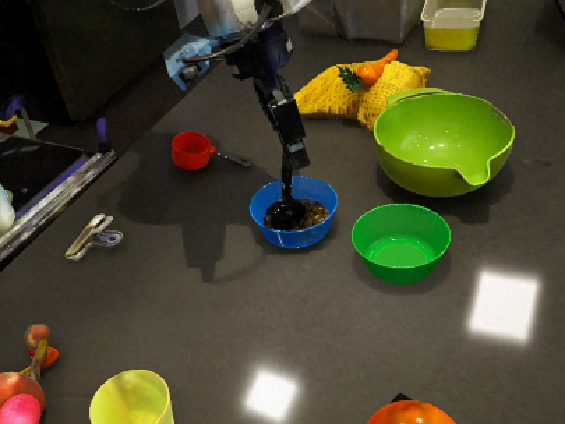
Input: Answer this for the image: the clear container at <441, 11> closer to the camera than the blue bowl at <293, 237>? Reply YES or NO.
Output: NO.
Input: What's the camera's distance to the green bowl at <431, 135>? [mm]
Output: 999
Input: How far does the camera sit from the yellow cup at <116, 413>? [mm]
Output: 651
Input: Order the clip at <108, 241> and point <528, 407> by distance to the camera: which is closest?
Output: point <528, 407>
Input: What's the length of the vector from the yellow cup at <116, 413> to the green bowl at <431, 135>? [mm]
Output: 615
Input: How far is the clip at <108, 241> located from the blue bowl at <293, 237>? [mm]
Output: 271
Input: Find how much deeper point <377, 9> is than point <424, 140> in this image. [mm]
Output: 267
